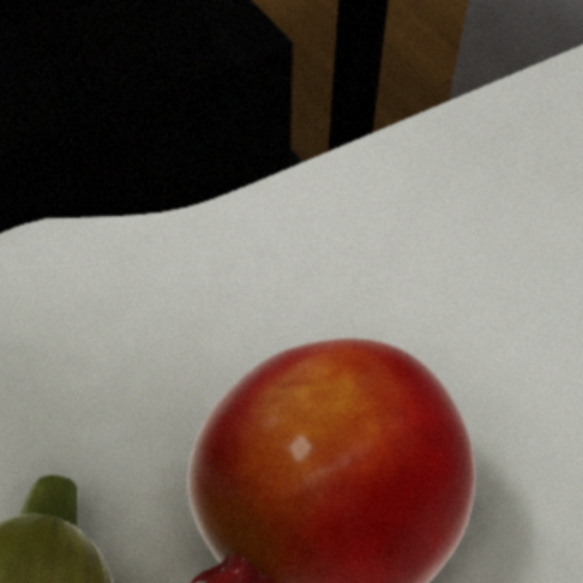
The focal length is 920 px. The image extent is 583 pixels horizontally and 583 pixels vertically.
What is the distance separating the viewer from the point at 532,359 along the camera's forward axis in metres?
0.32

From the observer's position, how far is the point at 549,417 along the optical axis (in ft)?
1.01

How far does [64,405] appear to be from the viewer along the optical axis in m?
0.31

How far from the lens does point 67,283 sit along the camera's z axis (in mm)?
339

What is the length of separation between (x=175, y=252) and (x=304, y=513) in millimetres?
160

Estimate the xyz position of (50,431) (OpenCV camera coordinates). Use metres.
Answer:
(-0.079, 0.046, 0.300)

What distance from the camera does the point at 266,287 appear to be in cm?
34.0

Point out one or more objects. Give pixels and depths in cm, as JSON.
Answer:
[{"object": "red pomegranate", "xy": [290, 489], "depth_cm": 21.4}]

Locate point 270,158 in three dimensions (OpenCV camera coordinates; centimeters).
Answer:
(-2.0, -12.4, 87.8)

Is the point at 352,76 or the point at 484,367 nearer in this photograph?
the point at 484,367

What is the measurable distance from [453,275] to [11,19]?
0.852 feet

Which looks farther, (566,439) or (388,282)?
(388,282)

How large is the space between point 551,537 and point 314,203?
0.522ft

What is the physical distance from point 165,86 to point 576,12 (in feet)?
2.17

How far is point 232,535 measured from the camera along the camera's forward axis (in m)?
0.23

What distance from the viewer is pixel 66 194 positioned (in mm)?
769

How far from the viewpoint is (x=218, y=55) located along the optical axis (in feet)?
2.56

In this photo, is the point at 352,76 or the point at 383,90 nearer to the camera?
the point at 352,76
